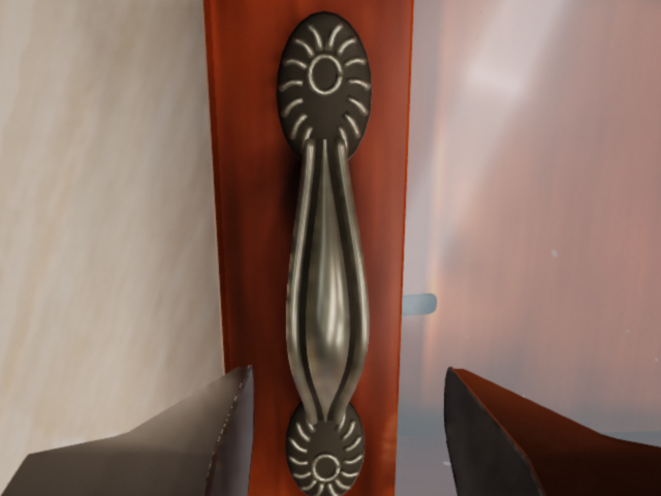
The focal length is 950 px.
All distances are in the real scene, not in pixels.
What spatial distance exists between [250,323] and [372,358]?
0.01 metres

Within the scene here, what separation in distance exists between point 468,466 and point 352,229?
0.03 meters

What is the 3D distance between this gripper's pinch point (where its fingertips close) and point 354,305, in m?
0.009

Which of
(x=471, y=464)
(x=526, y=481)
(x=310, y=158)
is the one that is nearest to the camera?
(x=526, y=481)

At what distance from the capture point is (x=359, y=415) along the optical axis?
118 millimetres

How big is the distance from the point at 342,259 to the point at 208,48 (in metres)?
0.03

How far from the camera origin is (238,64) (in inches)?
3.83

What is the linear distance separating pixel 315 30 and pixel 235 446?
4.3 cm

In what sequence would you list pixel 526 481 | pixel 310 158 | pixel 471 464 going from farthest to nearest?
1. pixel 310 158
2. pixel 471 464
3. pixel 526 481

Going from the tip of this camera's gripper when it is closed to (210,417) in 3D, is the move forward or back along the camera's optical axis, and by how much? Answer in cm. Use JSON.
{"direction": "back", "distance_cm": 2.6}

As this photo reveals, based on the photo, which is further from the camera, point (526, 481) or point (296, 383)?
point (296, 383)

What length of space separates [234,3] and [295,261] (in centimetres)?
2.7

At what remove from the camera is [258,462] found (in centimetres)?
12.0

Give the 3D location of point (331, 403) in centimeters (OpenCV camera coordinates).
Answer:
(0.0, 1.8, 11.2)

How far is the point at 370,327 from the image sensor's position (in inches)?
4.41

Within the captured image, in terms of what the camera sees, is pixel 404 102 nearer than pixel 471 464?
No

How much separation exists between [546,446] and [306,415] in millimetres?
57

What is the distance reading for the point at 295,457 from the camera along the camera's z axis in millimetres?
119

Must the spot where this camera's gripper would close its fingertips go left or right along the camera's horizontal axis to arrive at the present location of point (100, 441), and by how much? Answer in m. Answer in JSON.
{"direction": "left", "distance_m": 0.017}

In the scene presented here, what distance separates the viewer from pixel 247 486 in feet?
0.28

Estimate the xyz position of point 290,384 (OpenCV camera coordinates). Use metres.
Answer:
(-0.005, 0.017, 0.115)

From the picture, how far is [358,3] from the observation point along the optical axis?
0.312 ft

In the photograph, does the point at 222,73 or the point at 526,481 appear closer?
the point at 526,481

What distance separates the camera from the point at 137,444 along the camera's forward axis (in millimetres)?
62

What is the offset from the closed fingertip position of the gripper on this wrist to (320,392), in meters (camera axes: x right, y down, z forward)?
(-0.003, 0.002, 0.011)

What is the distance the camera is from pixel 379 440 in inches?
4.70

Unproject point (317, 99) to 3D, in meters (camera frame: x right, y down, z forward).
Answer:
(-0.001, -0.015, 0.098)
